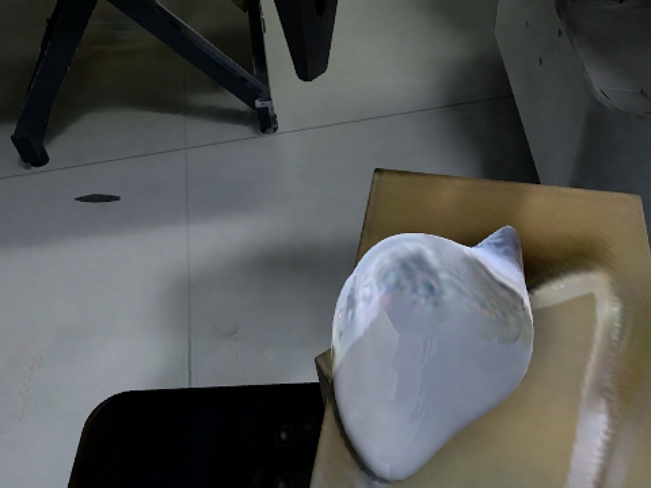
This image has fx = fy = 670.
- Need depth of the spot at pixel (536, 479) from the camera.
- 18.8 cm
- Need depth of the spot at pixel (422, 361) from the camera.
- 18.4 cm
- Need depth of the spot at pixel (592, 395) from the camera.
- 20.4 cm
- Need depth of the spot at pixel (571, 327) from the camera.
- 22.1 cm
